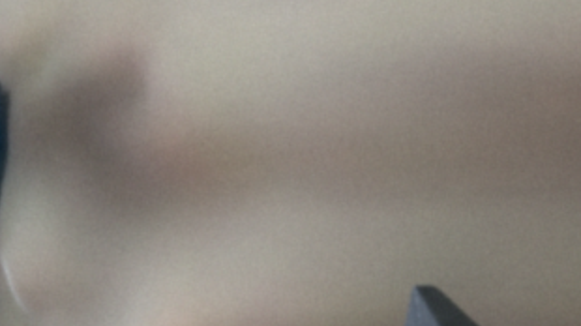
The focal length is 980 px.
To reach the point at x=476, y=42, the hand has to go right.
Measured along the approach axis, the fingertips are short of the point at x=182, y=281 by 11 centimeters.
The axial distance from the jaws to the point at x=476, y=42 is 6 centimeters.
